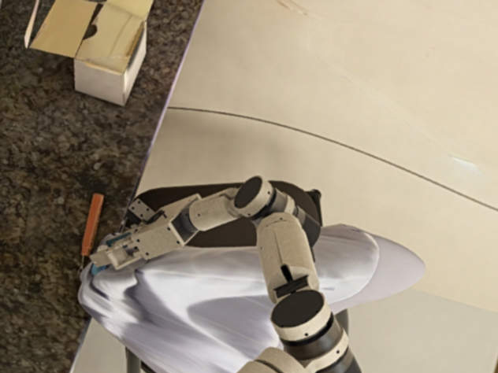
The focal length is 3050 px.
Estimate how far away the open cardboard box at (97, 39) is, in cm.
470.6
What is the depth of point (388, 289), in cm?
442.2
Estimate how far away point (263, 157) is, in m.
5.153
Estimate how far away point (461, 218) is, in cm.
514.9
